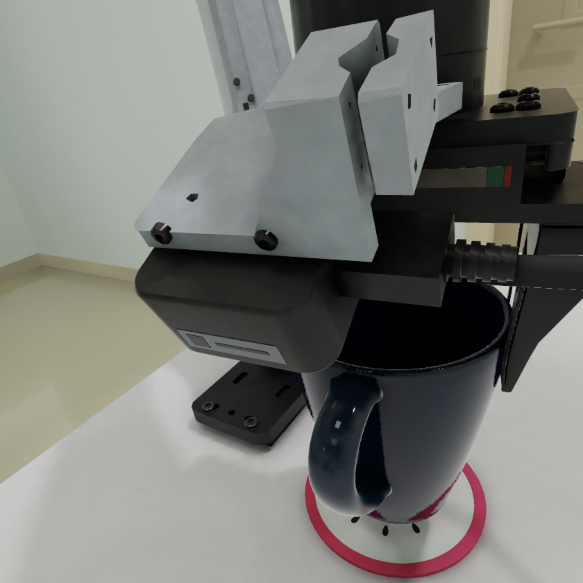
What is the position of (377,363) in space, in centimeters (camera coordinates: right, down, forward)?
(4.5, 3.8, 22.9)

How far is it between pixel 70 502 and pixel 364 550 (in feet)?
0.60

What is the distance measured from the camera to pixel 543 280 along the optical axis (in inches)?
2.90

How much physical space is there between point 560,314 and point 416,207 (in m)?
0.05

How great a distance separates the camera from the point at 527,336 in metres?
0.14

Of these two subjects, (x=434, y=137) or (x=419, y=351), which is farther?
(x=419, y=351)

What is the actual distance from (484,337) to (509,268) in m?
0.12

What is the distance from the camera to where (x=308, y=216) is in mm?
69

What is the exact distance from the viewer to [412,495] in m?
0.18

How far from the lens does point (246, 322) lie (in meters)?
0.08

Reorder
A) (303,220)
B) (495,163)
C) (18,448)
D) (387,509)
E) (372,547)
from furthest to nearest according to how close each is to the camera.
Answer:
(18,448)
(372,547)
(387,509)
(495,163)
(303,220)

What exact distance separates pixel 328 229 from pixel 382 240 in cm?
1.7

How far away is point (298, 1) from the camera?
0.409 feet

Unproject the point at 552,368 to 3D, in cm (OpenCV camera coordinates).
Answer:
(19.6, 5.8, 33.3)

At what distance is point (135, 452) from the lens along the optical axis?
30.5 cm

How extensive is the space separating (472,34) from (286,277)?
90 millimetres

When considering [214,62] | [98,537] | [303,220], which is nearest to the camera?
[303,220]

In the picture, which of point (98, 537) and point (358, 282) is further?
point (98, 537)

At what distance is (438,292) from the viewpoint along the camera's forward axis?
0.250 ft

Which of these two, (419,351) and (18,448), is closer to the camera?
(419,351)

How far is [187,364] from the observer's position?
1.313ft

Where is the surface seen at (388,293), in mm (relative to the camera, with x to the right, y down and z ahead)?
(18, 0, 81)

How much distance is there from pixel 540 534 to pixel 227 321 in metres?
0.22
